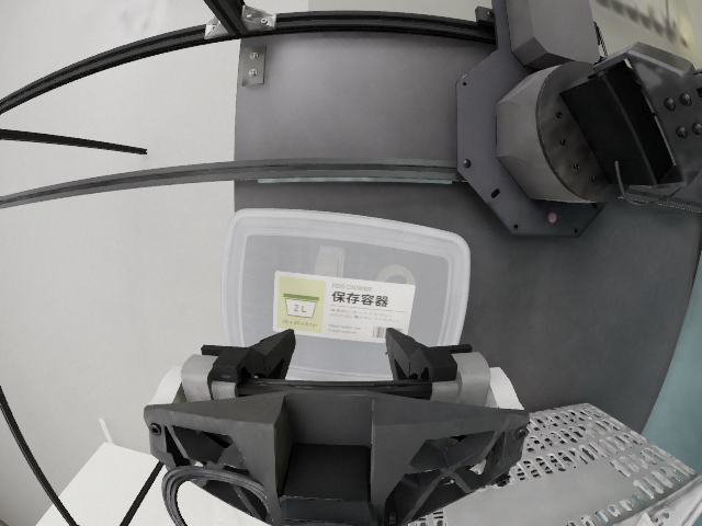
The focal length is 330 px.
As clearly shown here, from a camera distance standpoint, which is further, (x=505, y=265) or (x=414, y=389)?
(x=505, y=265)

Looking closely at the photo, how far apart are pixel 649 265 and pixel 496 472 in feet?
1.51

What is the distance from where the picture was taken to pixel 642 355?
38.4 centimetres

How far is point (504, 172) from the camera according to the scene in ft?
0.96

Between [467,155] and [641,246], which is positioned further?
[641,246]

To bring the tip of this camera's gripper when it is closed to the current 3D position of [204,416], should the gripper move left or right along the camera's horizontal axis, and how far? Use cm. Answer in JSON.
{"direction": "left", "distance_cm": 4.2}

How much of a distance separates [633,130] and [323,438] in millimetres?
259

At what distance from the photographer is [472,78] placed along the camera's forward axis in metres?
0.27

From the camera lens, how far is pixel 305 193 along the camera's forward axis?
0.33m

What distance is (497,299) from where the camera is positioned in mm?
358

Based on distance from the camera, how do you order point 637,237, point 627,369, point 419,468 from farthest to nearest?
point 627,369, point 637,237, point 419,468

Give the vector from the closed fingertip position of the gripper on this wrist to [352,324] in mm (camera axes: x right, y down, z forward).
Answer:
(8, 0, 59)

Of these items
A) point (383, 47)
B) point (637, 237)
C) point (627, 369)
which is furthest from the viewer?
point (627, 369)

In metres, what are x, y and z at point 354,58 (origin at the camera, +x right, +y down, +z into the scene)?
(0.004, -0.212, 0.303)

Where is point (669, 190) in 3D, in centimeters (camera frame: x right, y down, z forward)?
(47.5, -10.9, 32.9)

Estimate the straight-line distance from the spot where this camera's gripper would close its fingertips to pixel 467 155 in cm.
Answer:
20.5

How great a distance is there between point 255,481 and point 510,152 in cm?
29.6

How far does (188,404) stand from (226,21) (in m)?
0.32

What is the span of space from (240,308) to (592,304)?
42.5 cm

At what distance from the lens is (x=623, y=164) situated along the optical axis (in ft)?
0.61

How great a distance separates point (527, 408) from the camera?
393 millimetres

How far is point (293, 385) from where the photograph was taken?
0.13 metres

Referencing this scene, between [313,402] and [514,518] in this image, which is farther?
[514,518]

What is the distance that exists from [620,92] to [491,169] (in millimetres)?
149

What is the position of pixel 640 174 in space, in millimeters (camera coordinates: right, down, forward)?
(213, -65, 176)

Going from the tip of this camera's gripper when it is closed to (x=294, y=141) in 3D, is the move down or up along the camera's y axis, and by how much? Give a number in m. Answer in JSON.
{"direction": "up", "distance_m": 0.174}

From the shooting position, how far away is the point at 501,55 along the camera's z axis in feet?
0.87
